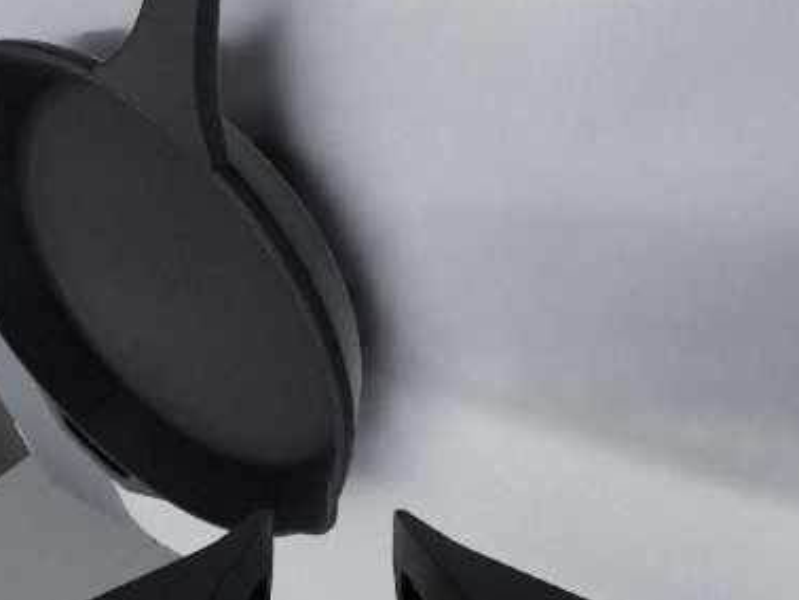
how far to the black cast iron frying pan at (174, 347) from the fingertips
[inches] 6
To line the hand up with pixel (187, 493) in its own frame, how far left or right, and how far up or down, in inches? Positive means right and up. (-3, -3)
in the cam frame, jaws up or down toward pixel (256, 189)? up
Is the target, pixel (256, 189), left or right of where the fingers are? left
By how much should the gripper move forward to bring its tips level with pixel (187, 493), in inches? 6
